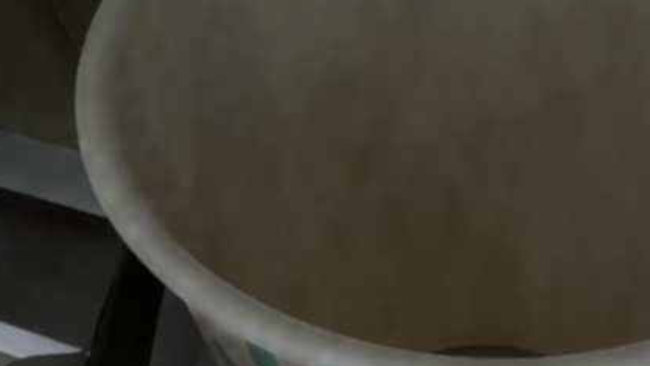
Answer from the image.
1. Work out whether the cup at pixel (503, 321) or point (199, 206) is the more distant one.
the cup at pixel (503, 321)
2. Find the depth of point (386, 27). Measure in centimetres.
16.7 cm
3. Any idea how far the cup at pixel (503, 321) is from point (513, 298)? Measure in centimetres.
0.7 cm
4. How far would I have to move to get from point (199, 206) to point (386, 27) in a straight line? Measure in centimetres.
4.0 cm
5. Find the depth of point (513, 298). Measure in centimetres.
20.7 cm
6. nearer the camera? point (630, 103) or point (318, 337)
point (318, 337)
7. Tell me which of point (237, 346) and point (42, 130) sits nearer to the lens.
point (237, 346)
